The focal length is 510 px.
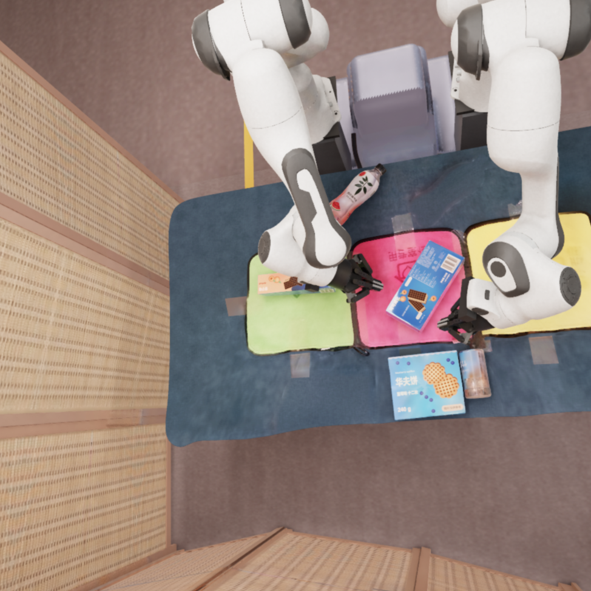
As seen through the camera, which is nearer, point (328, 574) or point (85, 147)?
point (328, 574)

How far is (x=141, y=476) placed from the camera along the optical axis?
1.885 metres

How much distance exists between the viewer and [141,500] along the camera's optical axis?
6.127 feet

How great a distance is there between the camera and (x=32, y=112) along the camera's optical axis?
4.807 feet

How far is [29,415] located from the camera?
1374mm

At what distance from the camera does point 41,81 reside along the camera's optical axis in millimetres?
1530

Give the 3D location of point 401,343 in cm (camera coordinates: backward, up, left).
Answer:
(-129.7, -12.1, -27.2)

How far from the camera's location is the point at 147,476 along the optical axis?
1.928 metres

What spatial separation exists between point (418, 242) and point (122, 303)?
1035mm

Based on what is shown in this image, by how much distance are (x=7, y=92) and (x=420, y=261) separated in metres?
1.203

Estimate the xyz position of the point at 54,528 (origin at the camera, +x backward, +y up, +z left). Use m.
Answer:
(-1.442, -0.661, 0.683)

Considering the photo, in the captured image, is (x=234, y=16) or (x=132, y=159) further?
(x=132, y=159)

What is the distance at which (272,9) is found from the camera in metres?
0.850

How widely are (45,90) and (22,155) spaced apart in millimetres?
292

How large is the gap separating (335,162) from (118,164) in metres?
0.828

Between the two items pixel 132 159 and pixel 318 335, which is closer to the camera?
pixel 318 335

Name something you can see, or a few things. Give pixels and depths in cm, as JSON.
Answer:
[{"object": "clear container", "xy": [472, 358], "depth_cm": 118.9}, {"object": "light blue cookie box", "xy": [437, 378], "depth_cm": 120.6}]

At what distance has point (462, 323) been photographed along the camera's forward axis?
112.8 centimetres
